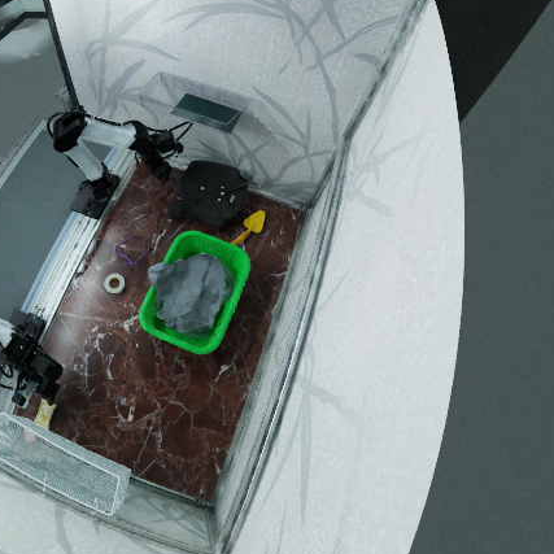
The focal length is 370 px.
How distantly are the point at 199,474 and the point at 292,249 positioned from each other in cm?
84.2

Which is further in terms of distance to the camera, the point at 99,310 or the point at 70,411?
the point at 99,310

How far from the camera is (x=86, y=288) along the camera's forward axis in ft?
3.768

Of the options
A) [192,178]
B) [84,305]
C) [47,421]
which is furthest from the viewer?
[192,178]

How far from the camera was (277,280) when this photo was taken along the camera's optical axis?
1307 millimetres

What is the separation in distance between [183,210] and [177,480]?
36.16 inches

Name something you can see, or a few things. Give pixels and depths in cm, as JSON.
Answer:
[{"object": "gray crumpled cloth", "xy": [183, 310], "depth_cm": 115.2}, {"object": "green plastic basket", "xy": [191, 243], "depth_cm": 123.4}, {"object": "clear plastic tray", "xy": [171, 88], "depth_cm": 110.7}, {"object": "white wire mesh basket", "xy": [13, 432], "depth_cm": 73.7}]

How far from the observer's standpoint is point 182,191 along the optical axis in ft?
4.280

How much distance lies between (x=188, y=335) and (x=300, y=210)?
0.650 meters

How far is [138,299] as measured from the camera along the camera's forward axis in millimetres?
1178

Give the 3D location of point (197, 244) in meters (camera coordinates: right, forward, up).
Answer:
(-0.269, 1.240, 0.111)

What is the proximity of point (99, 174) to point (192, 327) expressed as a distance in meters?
0.602

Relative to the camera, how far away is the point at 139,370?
1.096m

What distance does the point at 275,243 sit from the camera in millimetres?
1361

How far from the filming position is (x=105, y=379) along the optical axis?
1060mm

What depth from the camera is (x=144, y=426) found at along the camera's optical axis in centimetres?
103.8

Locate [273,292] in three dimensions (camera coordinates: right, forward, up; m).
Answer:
(-0.013, 1.288, -0.054)

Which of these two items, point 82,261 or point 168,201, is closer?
point 82,261
